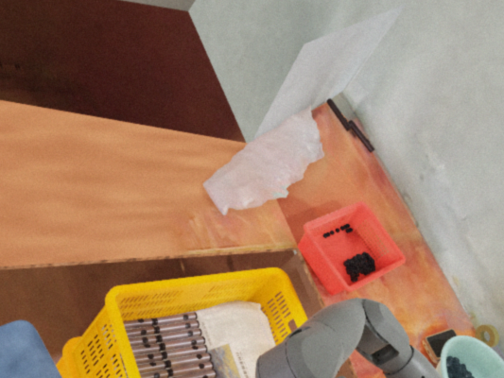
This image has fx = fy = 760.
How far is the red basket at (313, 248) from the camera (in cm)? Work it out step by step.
Real span ≈ 23.9 cm
Edges: (329, 213), (368, 282)
Span in pixels = sqrt((368 - 329)^2 + (282 - 213)^2) = 79 px
Distance = focal length * real span / span in pixels = 760 * 23.9 / 79 = 229.9 cm
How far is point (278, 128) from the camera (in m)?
2.583
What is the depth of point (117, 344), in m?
1.896
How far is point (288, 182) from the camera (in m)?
2.411
